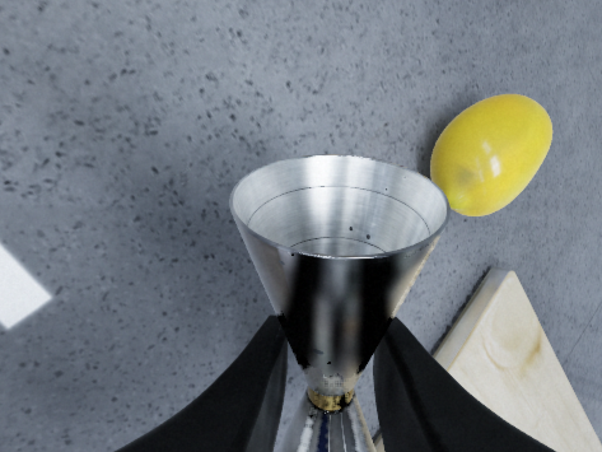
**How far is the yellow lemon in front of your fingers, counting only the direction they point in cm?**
10.2 centimetres

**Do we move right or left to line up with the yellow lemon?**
right

